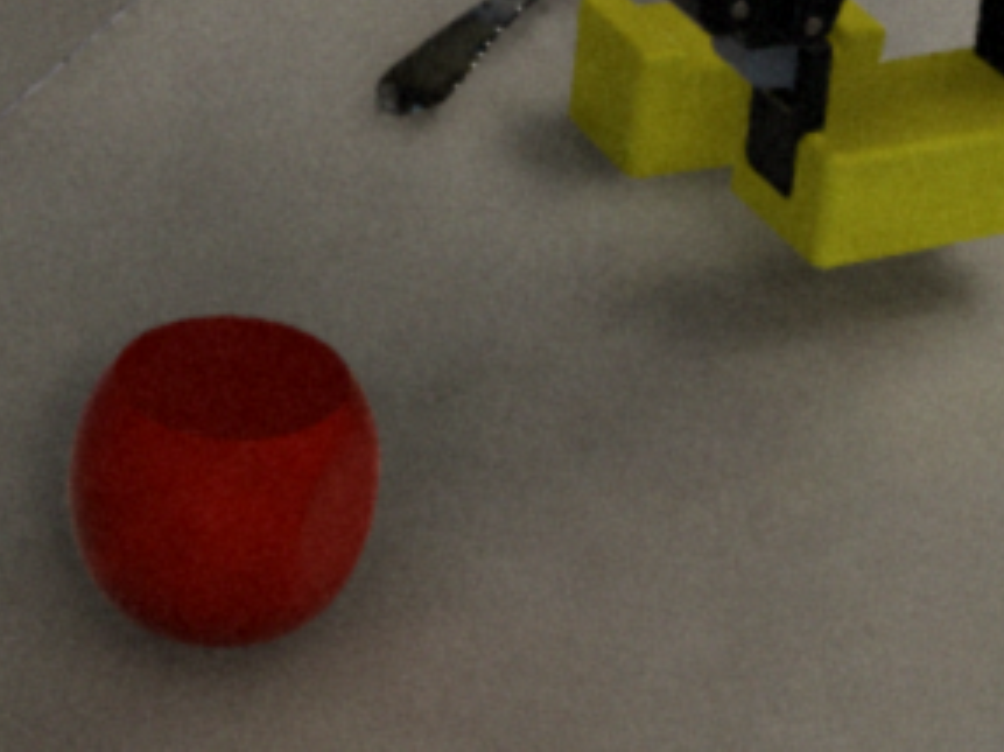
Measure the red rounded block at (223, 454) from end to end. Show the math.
Actual size ≈ 6.0 cm
Endpoints: (223, 315), (223, 646)
Size in pixels = 646 - 315 = 331 px
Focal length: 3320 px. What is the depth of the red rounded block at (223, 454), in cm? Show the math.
Distance from the camera = focal length * actual size / size in pixels = 3320 * 6.0 / 331 = 60.2 cm
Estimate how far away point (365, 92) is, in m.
0.796
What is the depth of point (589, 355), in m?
0.695
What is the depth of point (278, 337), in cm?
60.4
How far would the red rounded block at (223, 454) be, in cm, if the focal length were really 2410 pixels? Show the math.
Distance from the camera = focal length * actual size / size in pixels = 2410 * 6.0 / 331 = 43.7 cm
